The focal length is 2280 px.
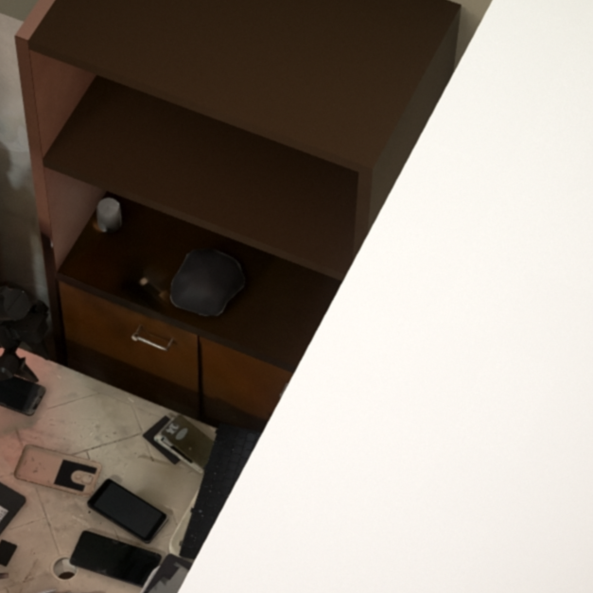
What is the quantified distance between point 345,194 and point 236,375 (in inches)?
21.21

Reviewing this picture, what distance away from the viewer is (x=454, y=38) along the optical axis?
4007 mm

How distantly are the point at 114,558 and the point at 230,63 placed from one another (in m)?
1.039

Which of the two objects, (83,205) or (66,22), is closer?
(66,22)

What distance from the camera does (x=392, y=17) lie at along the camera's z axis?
3939 mm

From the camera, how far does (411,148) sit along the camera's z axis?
400.9 centimetres

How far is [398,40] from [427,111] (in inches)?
6.59

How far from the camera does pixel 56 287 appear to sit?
4.535m

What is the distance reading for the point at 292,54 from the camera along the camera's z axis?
3.890 metres

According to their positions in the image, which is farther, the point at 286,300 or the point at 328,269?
the point at 286,300

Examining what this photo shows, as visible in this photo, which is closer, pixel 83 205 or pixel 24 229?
pixel 83 205

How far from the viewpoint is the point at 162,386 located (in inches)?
183.98

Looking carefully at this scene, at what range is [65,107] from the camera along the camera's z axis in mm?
4193

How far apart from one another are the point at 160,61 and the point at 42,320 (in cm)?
62.5

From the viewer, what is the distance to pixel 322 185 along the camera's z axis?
4154 millimetres

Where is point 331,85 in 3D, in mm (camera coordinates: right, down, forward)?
(59, -356, 3854)

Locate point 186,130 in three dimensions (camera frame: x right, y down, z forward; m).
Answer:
(-0.203, -0.308, 4.218)
